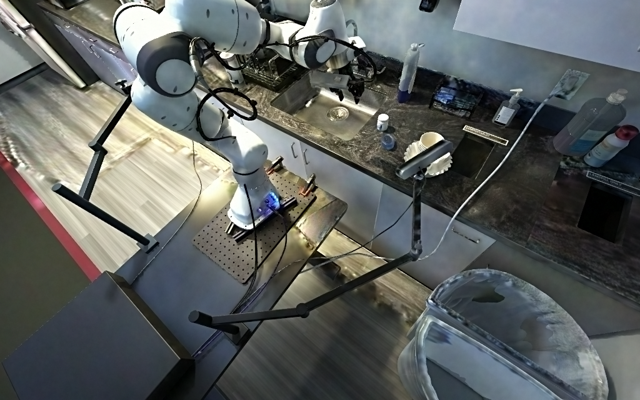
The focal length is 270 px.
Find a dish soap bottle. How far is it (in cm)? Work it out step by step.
Position in the image: (408, 79)
Endpoints: (402, 103), (413, 50)
Size in pixels = √((413 − 402)² + (103 − 50)²) = 54 px
True size ≈ 23.8 cm
Distance = focal length × true size / size in pixels = 270 × 23.8 / 54 = 119.0 cm
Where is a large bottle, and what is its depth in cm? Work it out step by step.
Position in the image: (579, 136)
Endpoints: (577, 113), (600, 138)
Size in pixels = √((600 − 577)² + (138 − 113)²) = 34 px
True size ≈ 12.3 cm
Distance = focal length × true size / size in pixels = 270 × 12.3 / 34 = 97.7 cm
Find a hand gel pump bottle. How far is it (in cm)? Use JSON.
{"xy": [505, 110], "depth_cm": 113.1}
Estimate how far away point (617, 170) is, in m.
1.019
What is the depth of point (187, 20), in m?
0.488
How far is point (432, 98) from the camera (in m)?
1.240
